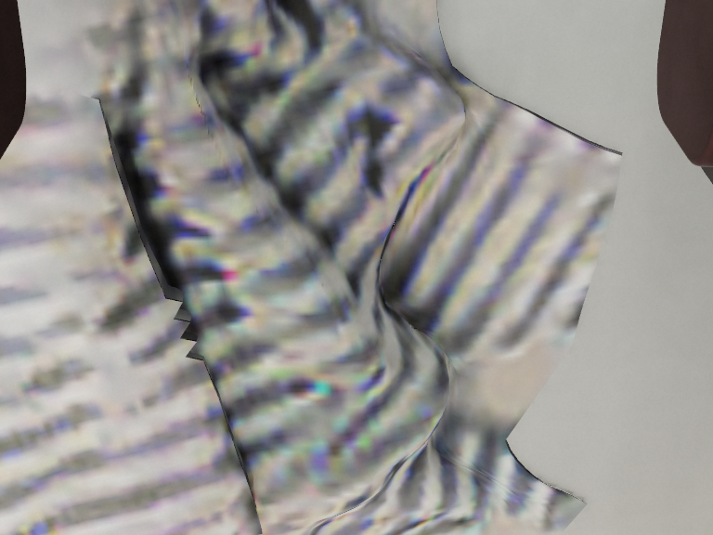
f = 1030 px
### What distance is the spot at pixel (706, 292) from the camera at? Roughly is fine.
Close to 29 cm.

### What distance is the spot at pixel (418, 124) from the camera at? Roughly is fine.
Close to 25 cm.

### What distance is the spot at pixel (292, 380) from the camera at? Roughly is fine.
Close to 26 cm.

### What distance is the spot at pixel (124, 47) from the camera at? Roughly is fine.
Close to 21 cm.

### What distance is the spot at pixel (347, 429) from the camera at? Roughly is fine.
Close to 26 cm.

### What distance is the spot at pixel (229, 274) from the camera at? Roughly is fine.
Close to 24 cm.

